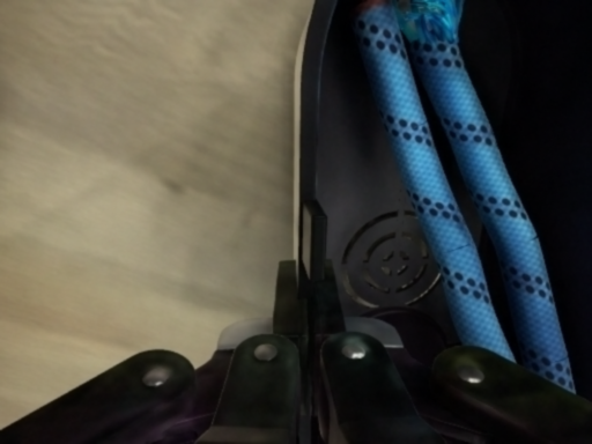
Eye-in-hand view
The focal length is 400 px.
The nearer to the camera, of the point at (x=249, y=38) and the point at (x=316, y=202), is the point at (x=316, y=202).
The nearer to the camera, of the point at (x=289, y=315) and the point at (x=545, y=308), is the point at (x=289, y=315).
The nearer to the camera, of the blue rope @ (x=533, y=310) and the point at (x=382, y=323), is the point at (x=382, y=323).
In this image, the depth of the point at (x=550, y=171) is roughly 5 in.
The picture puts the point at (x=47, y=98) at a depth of 5 in.
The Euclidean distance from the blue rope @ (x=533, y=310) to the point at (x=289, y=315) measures 3 in.
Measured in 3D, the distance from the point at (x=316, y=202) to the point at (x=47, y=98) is 5 in.
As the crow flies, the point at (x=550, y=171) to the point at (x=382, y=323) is 3 in.
